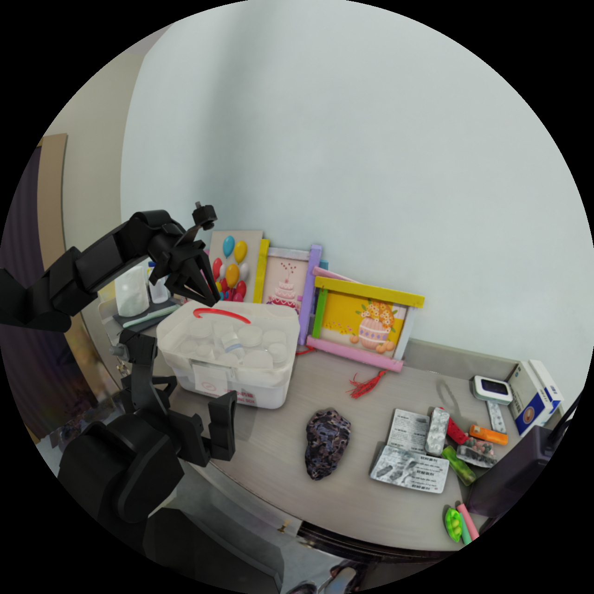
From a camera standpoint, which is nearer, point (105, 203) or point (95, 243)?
point (95, 243)

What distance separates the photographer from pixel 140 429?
0.348ft

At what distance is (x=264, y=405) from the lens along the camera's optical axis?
279 mm

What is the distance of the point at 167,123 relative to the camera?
54.7 centimetres

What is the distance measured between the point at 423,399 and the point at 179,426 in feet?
1.183

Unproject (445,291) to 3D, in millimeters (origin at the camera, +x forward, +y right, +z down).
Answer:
(323, 282, -10)

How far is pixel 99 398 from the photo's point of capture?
1010 millimetres

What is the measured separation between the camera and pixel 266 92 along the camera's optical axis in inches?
13.42

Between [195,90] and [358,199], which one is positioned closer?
[358,199]

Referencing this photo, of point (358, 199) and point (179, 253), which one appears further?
point (358, 199)

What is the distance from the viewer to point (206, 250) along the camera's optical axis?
24.00 inches

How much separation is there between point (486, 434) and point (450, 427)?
0.072m

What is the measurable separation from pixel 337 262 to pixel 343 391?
0.826 feet

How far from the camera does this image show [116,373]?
1.196m

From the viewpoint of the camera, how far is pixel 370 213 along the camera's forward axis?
353 mm

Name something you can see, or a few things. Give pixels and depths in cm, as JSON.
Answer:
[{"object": "narrow silver tablet strip", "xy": [492, 407], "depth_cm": 21.9}, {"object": "silver blister pack", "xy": [394, 464], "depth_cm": 17.6}, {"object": "white plastic box", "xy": [241, 342], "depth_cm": 23.9}]

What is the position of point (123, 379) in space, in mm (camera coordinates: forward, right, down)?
(164, -197, 94)

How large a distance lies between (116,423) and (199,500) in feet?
3.851
